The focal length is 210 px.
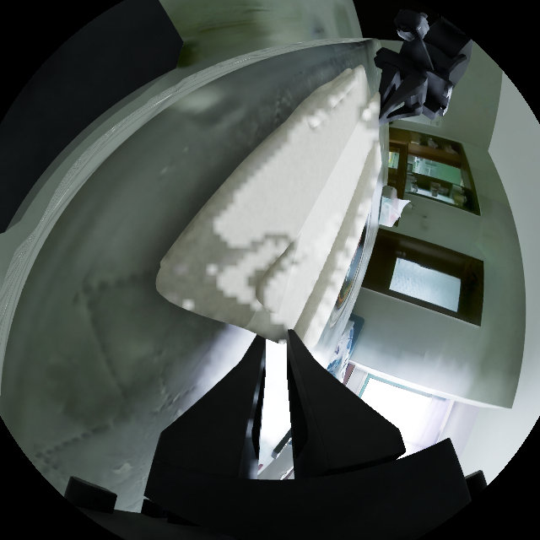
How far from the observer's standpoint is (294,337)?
0.092 m

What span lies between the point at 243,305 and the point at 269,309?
0.016m

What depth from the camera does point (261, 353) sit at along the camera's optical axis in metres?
0.077

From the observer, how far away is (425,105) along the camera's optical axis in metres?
0.153

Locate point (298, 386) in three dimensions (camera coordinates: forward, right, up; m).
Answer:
(0.065, 0.010, -0.040)

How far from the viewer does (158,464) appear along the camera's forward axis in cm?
2.6

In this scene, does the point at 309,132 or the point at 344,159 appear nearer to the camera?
the point at 309,132

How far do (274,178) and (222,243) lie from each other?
0.030 metres

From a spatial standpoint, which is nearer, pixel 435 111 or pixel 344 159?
pixel 344 159

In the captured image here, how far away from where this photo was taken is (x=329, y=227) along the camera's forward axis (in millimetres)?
116

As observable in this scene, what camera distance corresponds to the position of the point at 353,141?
0.122m

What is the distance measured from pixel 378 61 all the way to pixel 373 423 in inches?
12.66

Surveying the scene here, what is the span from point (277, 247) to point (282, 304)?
27 millimetres

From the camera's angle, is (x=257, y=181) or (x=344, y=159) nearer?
(x=257, y=181)

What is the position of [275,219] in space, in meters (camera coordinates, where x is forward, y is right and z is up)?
(0.072, 0.002, 0.018)

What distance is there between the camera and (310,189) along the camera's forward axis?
3.46 inches

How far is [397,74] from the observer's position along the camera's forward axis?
133mm

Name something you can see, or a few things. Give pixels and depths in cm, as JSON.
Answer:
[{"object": "cream folded cloth", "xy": [226, 271], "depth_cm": 6.0}]
